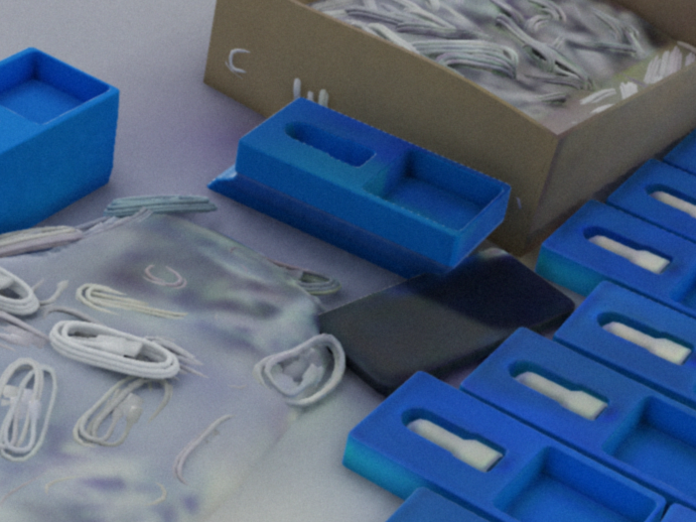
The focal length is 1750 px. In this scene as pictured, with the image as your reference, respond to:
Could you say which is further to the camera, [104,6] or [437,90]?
[104,6]

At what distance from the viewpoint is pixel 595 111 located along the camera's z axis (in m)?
1.282

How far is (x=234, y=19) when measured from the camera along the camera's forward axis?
1262mm

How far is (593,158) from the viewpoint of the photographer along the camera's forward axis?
3.871 ft

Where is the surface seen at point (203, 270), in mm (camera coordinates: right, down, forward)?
(-89, 6, 1070)

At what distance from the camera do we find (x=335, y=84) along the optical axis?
1.225 m

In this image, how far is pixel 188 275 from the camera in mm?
1063

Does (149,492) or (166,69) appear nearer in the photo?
(149,492)

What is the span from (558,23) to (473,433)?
50.1cm

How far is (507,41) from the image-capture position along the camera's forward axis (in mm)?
1349

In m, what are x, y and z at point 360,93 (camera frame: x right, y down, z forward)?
(0.009, -0.116, 1.213)

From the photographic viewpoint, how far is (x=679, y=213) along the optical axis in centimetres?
120.9

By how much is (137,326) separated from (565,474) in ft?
0.852

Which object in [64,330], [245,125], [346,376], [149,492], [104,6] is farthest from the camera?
[104,6]

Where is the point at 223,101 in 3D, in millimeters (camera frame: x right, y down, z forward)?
(-92, -118, 1287)

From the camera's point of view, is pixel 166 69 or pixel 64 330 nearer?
pixel 64 330

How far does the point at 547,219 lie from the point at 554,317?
0.306 feet

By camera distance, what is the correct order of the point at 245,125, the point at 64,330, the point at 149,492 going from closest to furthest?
the point at 149,492, the point at 64,330, the point at 245,125

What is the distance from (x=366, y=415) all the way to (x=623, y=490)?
0.502ft

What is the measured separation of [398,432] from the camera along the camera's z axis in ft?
3.186

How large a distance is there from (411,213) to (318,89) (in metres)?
0.191

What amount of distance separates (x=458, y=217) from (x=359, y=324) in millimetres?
106

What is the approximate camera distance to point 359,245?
1139mm
